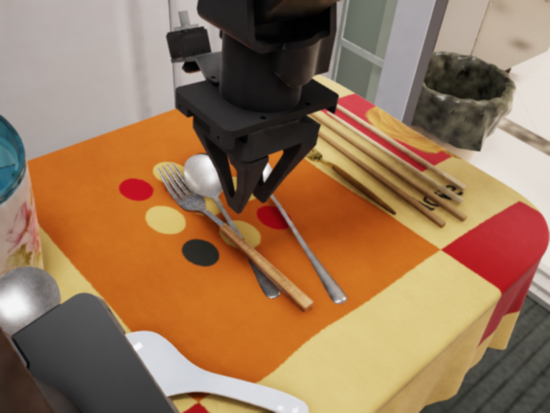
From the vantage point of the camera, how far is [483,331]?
0.490 m

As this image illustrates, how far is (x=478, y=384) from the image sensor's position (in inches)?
38.88

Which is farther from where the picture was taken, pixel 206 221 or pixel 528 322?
pixel 528 322

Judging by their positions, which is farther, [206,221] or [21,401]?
[206,221]

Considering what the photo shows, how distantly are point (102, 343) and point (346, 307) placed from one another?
0.955 ft

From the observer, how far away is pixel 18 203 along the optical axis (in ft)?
1.146

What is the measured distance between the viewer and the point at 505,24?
154.5cm

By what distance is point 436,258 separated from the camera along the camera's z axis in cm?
48.3

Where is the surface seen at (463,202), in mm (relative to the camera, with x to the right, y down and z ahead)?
(199, -4, 546)

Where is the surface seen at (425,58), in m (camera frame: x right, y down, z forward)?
(0.343, -0.336, 1.177)

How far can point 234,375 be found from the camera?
1.245 feet

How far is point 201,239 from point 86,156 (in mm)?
177

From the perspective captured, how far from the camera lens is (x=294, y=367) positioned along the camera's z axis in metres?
0.388

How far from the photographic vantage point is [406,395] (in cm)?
41.6

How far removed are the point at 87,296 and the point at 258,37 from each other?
198 mm

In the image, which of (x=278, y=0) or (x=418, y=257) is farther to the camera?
(x=418, y=257)

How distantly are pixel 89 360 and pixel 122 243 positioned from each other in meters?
0.311

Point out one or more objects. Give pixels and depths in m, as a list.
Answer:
- brown chopstick (402, 174): 0.564 m
- silver spoon (326, 279): 0.450 m
- fork (305, 303): 0.422 m
- pale chopstick (419, 173): 0.570 m
